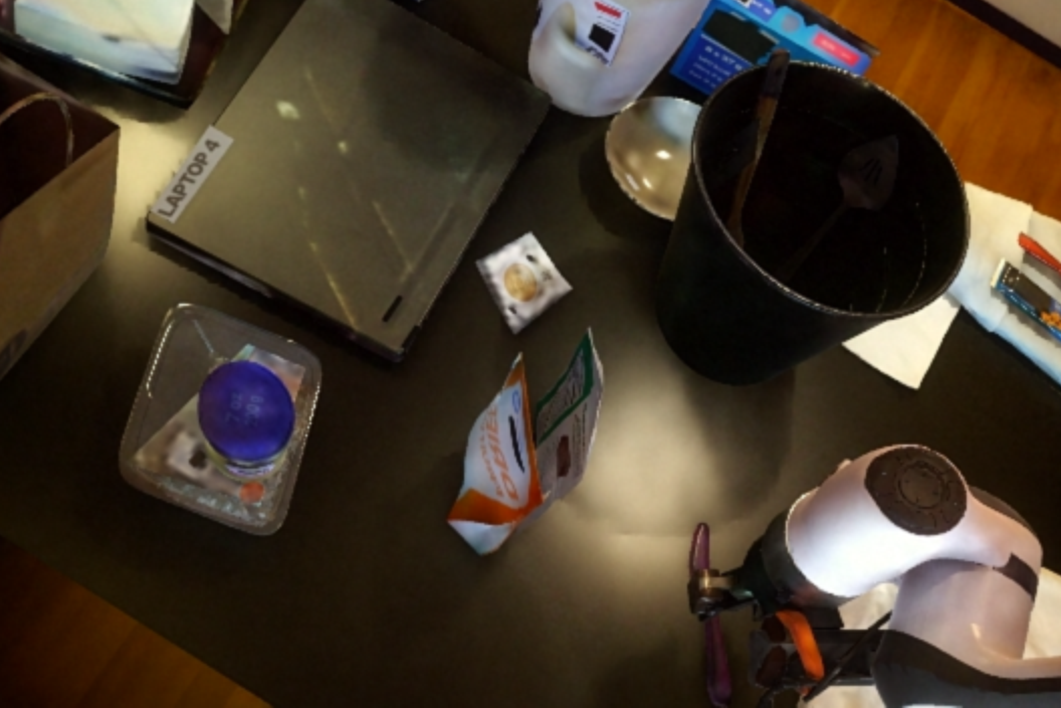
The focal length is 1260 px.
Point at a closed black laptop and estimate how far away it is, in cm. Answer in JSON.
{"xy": [330, 206], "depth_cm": 129.7}
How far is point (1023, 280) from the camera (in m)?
1.47
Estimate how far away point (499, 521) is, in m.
1.10
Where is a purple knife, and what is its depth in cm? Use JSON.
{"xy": [712, 638], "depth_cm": 120.5}
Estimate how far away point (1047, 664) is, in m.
0.84
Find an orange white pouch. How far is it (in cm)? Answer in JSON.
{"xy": [509, 451], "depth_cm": 109.0}
